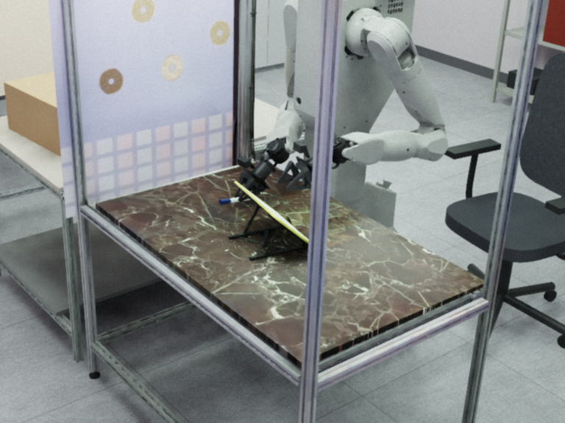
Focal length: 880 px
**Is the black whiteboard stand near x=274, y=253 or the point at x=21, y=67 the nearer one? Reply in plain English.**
The closer one is the black whiteboard stand near x=274, y=253.

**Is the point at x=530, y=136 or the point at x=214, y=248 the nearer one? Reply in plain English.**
The closer one is the point at x=214, y=248.

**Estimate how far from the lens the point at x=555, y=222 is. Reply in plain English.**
Approximately 3.58 m.

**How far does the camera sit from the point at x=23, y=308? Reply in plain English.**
Estimated at 3.74 m.

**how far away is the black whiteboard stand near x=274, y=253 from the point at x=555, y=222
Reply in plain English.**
Best guess: 1.45 m.

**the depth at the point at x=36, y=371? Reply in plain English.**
Close to 3.35 m.

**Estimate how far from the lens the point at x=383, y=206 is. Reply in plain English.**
About 3.43 m from the camera.

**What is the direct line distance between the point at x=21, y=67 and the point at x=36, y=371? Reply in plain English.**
approx 1.55 m

